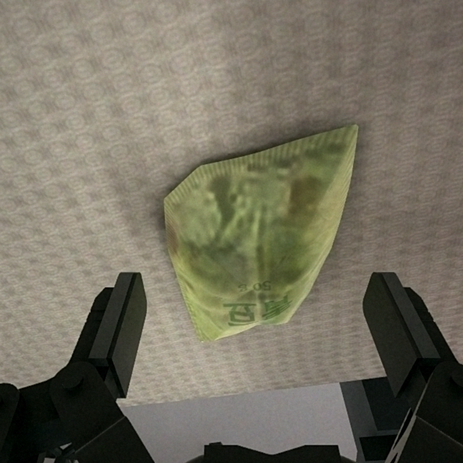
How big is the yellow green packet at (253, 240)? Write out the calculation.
True size ≈ 7.7 cm
Opposite edges: (172, 263), (340, 217)
Size in pixels = √((340 - 172)² + (263 - 217)²) = 174 px
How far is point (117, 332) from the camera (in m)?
0.105
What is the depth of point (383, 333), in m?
0.120
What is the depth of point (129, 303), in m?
0.116
